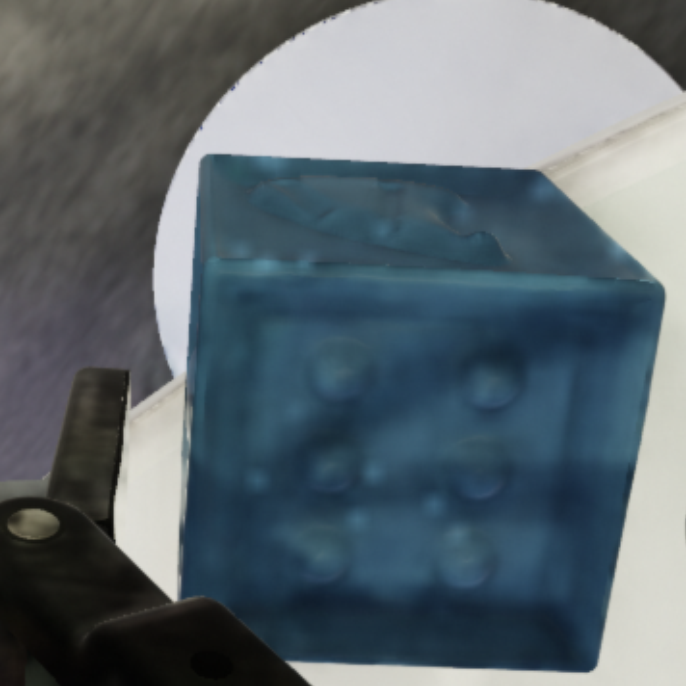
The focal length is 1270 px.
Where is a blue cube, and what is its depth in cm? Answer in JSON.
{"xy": [488, 390], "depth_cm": 15.3}
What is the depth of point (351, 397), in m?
0.156
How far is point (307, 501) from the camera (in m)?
0.161
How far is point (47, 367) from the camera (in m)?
1.365
